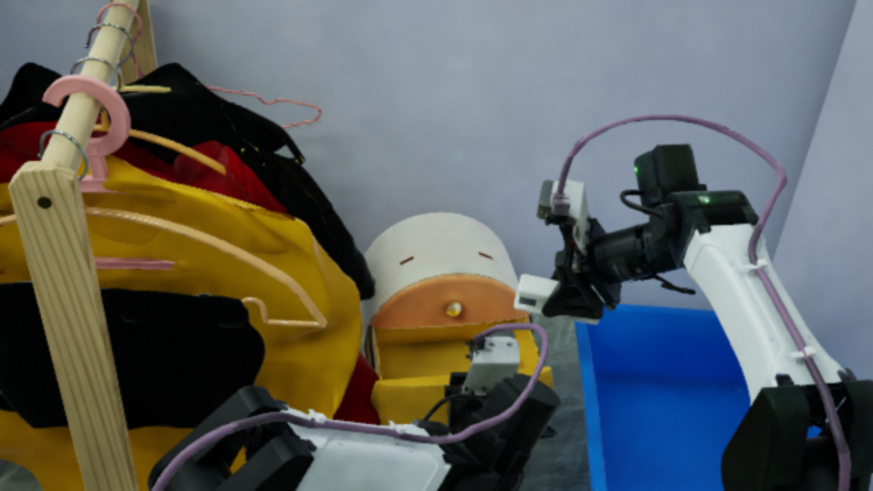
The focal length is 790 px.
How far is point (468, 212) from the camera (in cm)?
128.3
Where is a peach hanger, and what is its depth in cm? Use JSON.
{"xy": [247, 255], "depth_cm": 72.2}
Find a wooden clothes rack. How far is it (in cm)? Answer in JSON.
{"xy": [72, 333], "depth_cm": 67.9}
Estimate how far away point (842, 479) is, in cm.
57.3
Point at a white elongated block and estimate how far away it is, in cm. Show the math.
Pixel: (525, 296)
Edges: (531, 312), (539, 277)
Apparent span = sqrt((539 - 531)**2 + (312 - 277)**2) = 36 px
Physical span ~ 4.6 cm
Depth = focal length * physical span / apparent span = 790 * 4.6 / 36 = 100.9 cm
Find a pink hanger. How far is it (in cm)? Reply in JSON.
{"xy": [60, 90], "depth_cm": 74.3}
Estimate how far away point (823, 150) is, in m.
1.19
